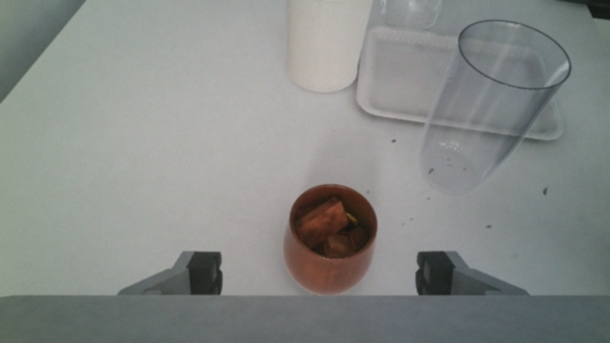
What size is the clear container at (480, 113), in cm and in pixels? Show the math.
True size ≈ 16.3 cm
Edges: (423, 179), (533, 28)
Size in the image = √((533 - 423)² + (179 - 28)²) = 187 px
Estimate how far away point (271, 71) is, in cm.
53.1
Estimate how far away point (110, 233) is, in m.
0.38
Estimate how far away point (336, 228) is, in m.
0.34
